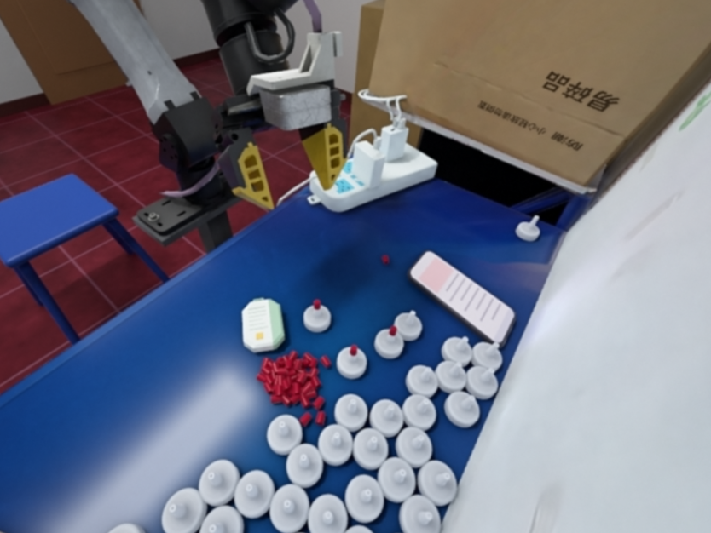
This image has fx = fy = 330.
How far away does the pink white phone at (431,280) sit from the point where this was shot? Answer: around 45.0 cm
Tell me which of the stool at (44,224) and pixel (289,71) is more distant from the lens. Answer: the stool at (44,224)
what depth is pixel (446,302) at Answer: around 42.8 cm
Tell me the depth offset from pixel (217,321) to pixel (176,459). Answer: around -9.4 cm
